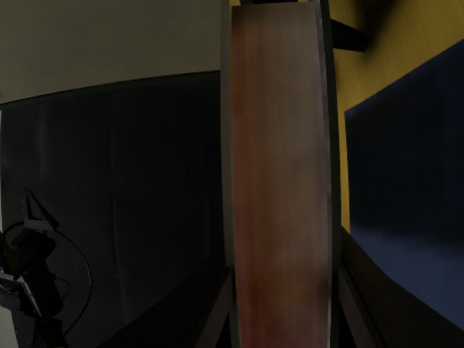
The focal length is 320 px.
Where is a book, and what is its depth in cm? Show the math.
Pixel: (303, 215)
Edges: (222, 207), (340, 204)
Size in the image = √((340 - 222)² + (207 - 204)²) = 118 px
Actual size ≈ 2.7 cm
Distance from the camera = focal length × actual size / size in the image = 320 × 2.7 / 118 = 7.3 cm
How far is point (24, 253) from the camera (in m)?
0.359
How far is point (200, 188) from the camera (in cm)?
106.8
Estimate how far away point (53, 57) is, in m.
0.236
